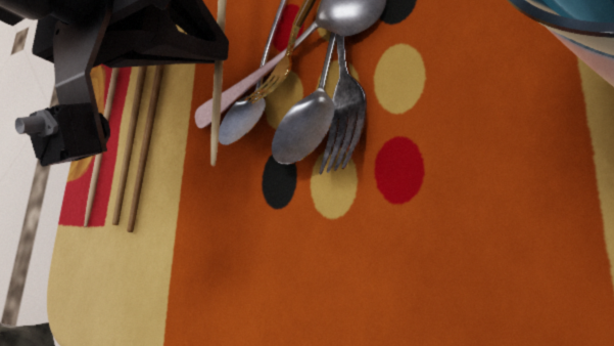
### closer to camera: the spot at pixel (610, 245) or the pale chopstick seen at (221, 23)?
The spot at pixel (610, 245)

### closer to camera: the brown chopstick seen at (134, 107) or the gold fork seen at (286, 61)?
The gold fork

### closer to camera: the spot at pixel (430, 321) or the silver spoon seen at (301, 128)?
The spot at pixel (430, 321)

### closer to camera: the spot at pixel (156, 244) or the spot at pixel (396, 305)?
The spot at pixel (396, 305)

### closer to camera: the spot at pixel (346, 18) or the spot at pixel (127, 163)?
The spot at pixel (346, 18)

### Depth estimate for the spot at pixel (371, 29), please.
382 mm

